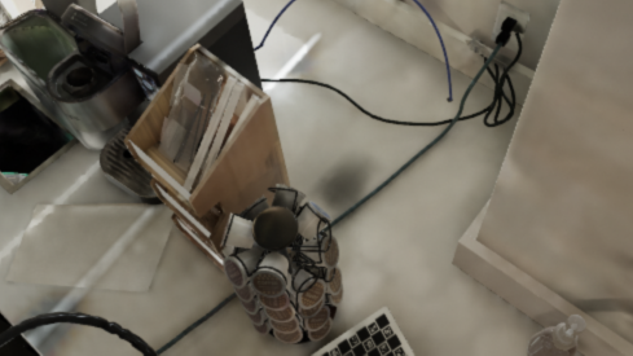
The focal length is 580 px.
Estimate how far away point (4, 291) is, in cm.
109.4
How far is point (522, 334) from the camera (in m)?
1.059
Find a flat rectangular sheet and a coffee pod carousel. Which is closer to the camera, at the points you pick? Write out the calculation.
Flat rectangular sheet: pixel (75, 237), depth ≈ 115.9 cm
Coffee pod carousel: pixel (276, 228), depth ≈ 80.7 cm
Comparison: 80.7 < 115.9
Closer to the camera: coffee pod carousel
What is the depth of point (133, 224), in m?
1.175
